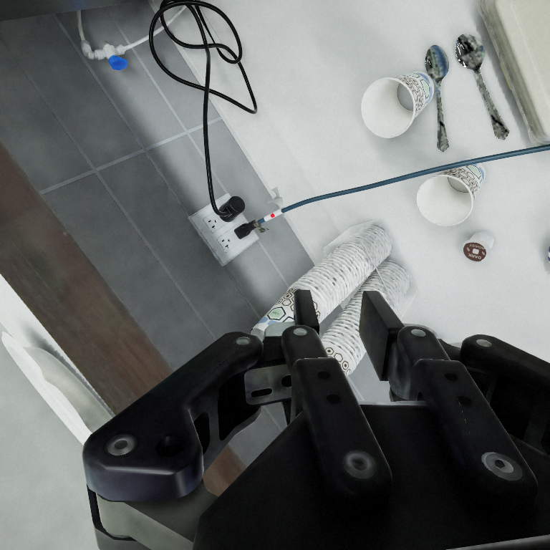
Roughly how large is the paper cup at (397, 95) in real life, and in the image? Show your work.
Physical span ~ 12.0 cm
Edges: (369, 130), (417, 71)
Apparent span = sqrt((417 - 369)**2 + (130 - 71)**2) = 76 px
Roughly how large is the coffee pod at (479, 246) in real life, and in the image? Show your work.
Physical span ~ 6.2 cm
Edges: (467, 259), (491, 234)
Apparent span = sqrt((491 - 467)**2 + (259 - 234)**2) = 35 px
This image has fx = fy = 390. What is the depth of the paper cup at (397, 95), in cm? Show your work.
Distance = focal length * physical span / apparent span = 390 * 12.0 / 76 = 61.6 cm
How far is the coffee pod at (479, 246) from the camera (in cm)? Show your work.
Distance = focal length * physical span / apparent span = 390 * 6.2 / 35 = 69.1 cm
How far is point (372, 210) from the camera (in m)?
0.85
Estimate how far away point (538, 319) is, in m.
0.74
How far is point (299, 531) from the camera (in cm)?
6.4
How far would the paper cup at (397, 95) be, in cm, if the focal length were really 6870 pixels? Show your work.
Distance = focal length * physical span / apparent span = 6870 * 12.0 / 76 = 1084.7 cm
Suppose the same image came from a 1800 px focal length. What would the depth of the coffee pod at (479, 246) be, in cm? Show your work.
Distance = focal length * physical span / apparent span = 1800 * 6.2 / 35 = 318.9 cm
